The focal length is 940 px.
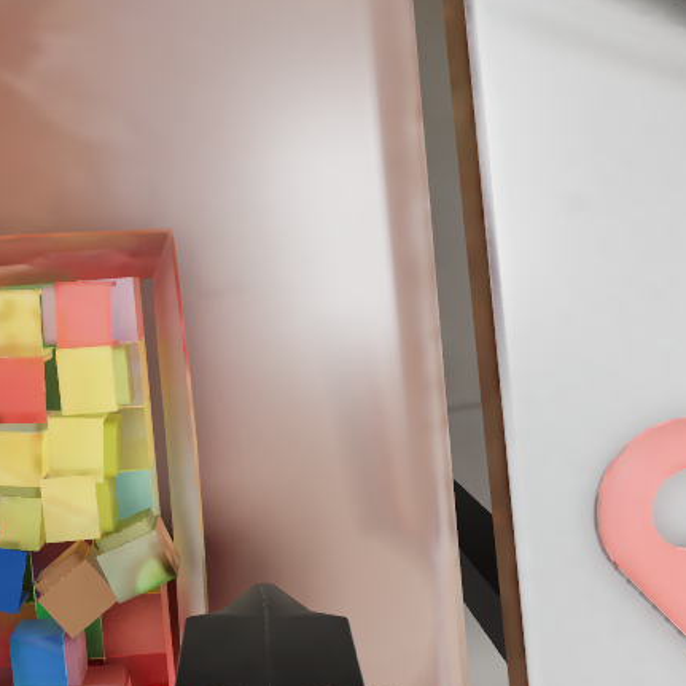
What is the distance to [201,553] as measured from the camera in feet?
0.676

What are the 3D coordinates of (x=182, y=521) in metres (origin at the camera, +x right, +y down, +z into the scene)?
(-0.040, 0.044, 0.227)

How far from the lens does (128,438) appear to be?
222 millimetres

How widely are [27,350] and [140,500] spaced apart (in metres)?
0.046

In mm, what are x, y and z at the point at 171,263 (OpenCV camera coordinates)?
(-38, -17, 203)

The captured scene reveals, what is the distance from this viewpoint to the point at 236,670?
0.397ft

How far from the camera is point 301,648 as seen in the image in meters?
0.129

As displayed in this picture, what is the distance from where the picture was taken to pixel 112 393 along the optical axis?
0.209 meters

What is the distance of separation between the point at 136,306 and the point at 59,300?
2.2cm

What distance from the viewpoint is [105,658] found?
0.225m

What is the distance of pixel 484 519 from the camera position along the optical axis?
2.036 ft

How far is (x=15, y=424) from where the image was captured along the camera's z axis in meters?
0.207

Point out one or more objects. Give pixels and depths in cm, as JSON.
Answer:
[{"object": "yellow block", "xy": [93, 451], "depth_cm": 20.9}]
